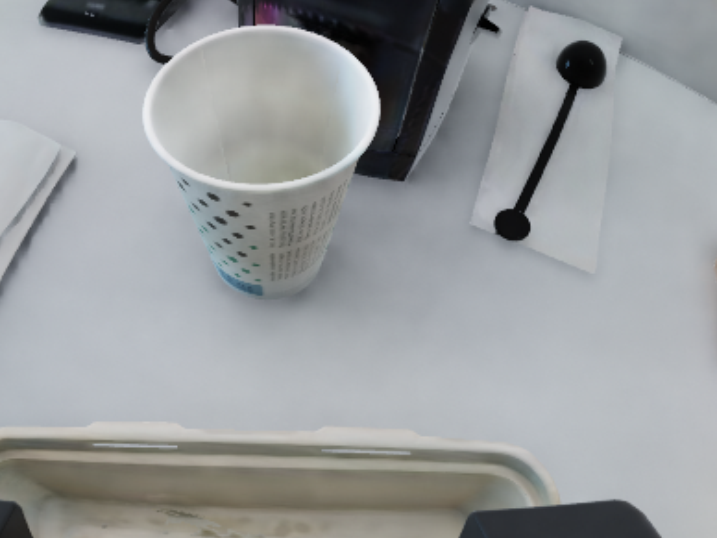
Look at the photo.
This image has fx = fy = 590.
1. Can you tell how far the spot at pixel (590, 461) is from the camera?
279 millimeters
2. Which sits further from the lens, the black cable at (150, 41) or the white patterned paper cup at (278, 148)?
the black cable
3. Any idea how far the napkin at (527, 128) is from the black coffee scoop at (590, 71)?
81 millimeters
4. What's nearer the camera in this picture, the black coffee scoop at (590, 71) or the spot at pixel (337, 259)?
the spot at pixel (337, 259)
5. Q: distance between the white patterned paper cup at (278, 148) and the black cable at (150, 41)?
144 millimeters
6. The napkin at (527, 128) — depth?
381 millimeters
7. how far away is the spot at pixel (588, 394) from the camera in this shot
297 millimeters
